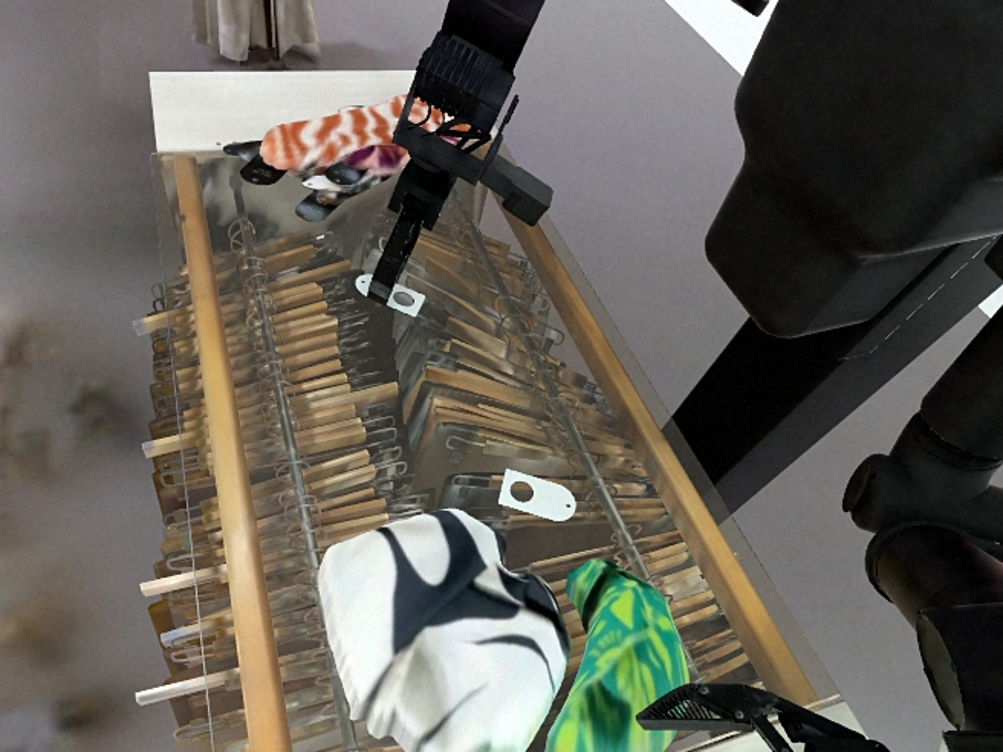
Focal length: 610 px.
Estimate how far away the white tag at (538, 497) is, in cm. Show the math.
Real size ≈ 8.8 cm
Endpoints: (501, 486), (574, 508)
Size in the image = sqrt((574 - 501)^2 + (508 - 486)^2) = 76 px
Distance from the camera = focal length * real size / size in the image = 610 * 8.8 / 76 = 70.6 cm
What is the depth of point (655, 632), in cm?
58.1
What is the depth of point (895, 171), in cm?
48.1
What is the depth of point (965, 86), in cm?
42.3
